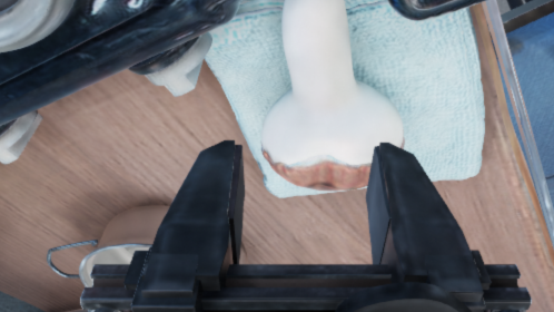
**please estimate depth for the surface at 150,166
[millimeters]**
Approx. 259 millimeters.

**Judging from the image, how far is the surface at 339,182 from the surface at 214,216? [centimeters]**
Approx. 7 centimeters.

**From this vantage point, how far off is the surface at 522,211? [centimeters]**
Approx. 25 centimeters.

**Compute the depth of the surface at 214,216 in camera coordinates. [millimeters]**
Approx. 119 millimeters.

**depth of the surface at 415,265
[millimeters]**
Approx. 105 millimeters.

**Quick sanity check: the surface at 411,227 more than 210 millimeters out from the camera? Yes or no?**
No.

